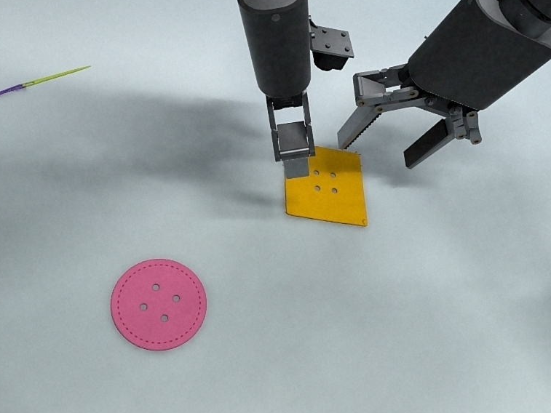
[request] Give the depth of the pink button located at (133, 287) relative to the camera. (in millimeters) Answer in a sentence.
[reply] The camera sees the pink button located at (133, 287) at a depth of 451 mm.
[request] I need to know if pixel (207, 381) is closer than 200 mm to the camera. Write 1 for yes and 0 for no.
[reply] 0
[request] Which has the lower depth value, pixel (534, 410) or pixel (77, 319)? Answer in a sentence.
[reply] Comparing pixel (534, 410) with pixel (77, 319), the nearer to the camera is pixel (77, 319).
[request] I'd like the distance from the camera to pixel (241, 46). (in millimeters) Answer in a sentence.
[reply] In this image, the depth of pixel (241, 46) is roughly 636 mm.
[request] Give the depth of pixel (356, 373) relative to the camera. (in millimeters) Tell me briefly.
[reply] The range from the camera to pixel (356, 373) is 479 mm.
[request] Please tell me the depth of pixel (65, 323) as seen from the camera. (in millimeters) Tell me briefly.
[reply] Pixel (65, 323) sits 424 mm from the camera.
